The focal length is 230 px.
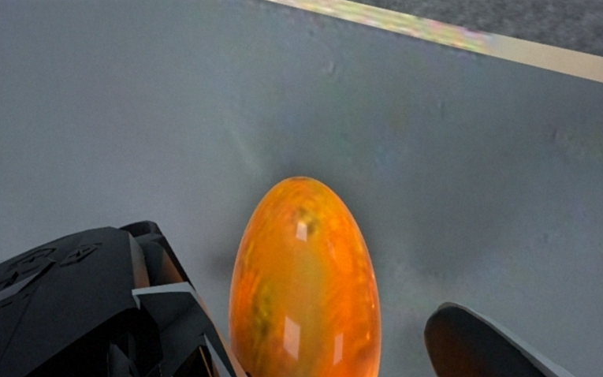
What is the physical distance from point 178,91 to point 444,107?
0.479 feet

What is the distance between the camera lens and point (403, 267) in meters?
0.127

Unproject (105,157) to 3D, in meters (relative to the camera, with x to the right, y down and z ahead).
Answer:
(-0.109, -0.017, 0.126)

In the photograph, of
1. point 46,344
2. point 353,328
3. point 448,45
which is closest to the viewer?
point 46,344

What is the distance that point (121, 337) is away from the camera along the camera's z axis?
14 mm

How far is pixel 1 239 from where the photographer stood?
0.418 feet

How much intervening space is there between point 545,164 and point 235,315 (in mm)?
175

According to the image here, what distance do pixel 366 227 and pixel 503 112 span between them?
9.8 cm

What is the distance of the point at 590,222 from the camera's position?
12.6cm

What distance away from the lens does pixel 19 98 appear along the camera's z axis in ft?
0.409

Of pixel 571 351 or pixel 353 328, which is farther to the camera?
pixel 571 351

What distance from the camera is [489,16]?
34.38 inches

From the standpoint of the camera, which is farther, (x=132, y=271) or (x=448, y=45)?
(x=448, y=45)

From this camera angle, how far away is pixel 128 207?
127 millimetres

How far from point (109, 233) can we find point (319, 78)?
0.123m

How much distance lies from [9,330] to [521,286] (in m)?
0.188

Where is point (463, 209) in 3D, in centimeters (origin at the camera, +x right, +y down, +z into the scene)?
(9.0, 1.2, 12.6)

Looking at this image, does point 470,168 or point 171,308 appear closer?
point 171,308

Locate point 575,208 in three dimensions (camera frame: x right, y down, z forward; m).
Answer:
(0.152, 0.011, 0.126)

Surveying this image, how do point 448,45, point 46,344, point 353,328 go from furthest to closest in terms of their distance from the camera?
point 448,45 > point 353,328 > point 46,344

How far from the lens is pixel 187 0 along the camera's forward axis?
123 mm

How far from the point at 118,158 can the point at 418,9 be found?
114.7 cm

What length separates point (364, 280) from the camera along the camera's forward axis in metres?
0.080
